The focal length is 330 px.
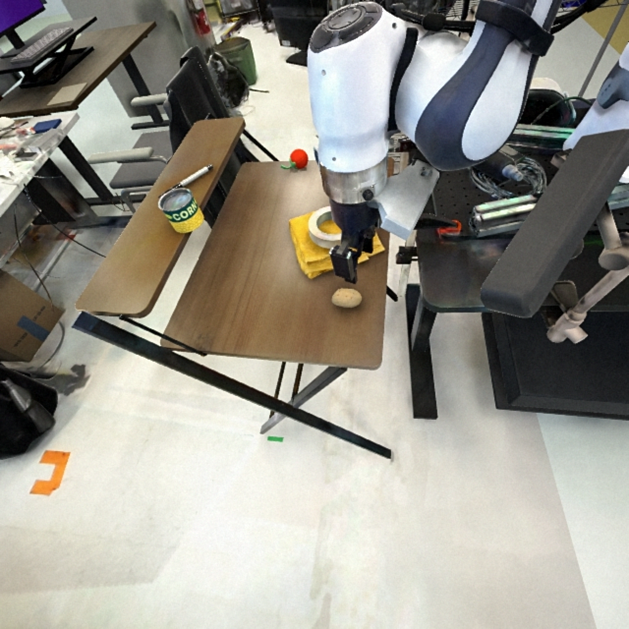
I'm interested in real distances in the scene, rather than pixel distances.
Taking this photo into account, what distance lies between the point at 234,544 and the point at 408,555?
547 millimetres

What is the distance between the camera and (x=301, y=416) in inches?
34.06

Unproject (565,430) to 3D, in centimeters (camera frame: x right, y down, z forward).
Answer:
(84.8, 39.3, 109.9)

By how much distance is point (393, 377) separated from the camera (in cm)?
128.5

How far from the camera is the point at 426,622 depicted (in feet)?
2.927

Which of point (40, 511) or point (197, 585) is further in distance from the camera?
point (40, 511)

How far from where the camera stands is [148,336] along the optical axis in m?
1.569

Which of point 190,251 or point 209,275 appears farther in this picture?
point 190,251

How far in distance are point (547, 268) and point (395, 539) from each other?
106.2 centimetres

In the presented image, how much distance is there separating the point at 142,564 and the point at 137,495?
8.39 inches

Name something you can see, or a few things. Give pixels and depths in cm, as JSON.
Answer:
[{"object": "corn can", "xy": [180, 218], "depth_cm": 61.4}, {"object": "beige potato", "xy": [349, 298], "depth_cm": 62.0}]

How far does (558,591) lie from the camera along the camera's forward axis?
35.01 inches

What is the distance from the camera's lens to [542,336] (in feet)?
3.336

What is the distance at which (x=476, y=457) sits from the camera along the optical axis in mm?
1093

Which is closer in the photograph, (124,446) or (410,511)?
(410,511)

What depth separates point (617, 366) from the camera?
93.8cm

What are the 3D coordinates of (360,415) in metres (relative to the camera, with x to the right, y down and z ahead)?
(0.172, 0.379, 1.224)

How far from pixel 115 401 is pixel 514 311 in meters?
1.582
